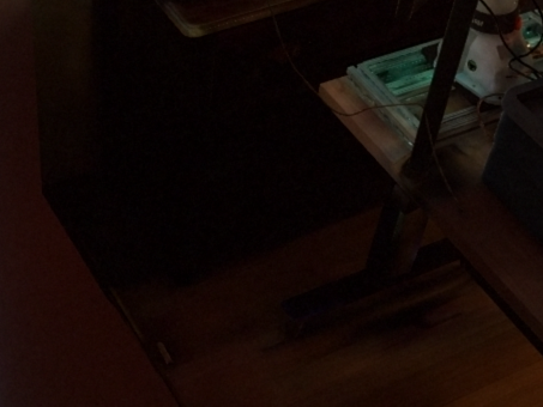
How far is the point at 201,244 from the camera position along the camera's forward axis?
2.875 m

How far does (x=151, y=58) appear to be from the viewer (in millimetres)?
2540

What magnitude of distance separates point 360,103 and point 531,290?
1.748 ft

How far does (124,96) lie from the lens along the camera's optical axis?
9.088 feet

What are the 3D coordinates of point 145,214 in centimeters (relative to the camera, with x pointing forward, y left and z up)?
(291.1, 33.4, -3.0)

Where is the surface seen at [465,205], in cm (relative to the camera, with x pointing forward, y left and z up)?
(203.1, -35.4, -0.4)

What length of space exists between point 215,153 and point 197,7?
43.7 centimetres

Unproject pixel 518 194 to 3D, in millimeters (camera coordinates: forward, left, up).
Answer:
(1997, -442, 15)

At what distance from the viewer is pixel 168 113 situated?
8.393 feet

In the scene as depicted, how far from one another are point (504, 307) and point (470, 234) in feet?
0.591

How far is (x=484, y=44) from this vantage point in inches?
84.86

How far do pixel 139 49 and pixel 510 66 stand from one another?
904mm

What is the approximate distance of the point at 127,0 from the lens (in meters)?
2.554

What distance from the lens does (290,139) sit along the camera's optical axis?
9.125ft

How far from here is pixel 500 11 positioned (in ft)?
7.003

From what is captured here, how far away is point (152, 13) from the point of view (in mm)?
2455

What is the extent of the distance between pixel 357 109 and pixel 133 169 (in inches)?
34.51

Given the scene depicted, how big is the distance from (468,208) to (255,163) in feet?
2.781
